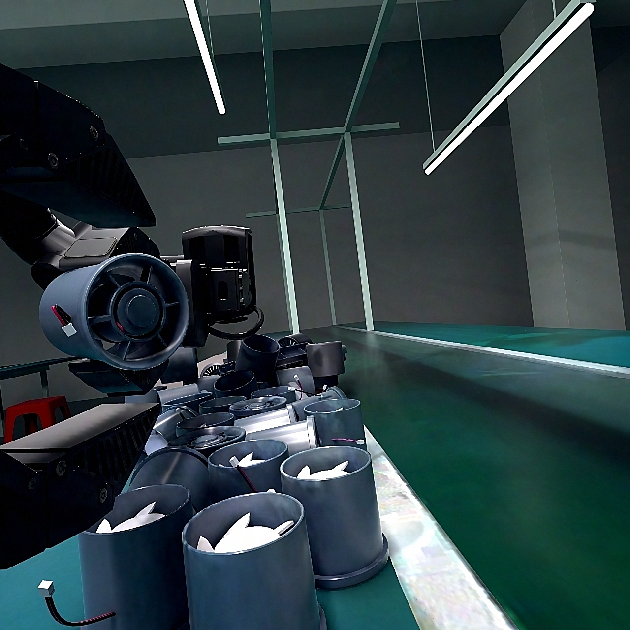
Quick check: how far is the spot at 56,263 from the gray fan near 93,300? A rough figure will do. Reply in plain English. The straight-line distance between the spot at 56,263 and the gray fan near 93,300 is 45 cm.
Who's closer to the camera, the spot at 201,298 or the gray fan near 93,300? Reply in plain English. The spot at 201,298 and the gray fan near 93,300 differ in depth, and the closer of them is the gray fan near 93,300.
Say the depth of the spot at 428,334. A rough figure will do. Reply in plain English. The spot at 428,334 is at a depth of 172 cm.
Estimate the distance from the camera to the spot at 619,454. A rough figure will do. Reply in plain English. The spot at 619,454 lies at roughly 36 cm from the camera.
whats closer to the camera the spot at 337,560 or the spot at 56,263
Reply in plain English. Between the spot at 337,560 and the spot at 56,263, the one closer to the camera is the spot at 337,560.
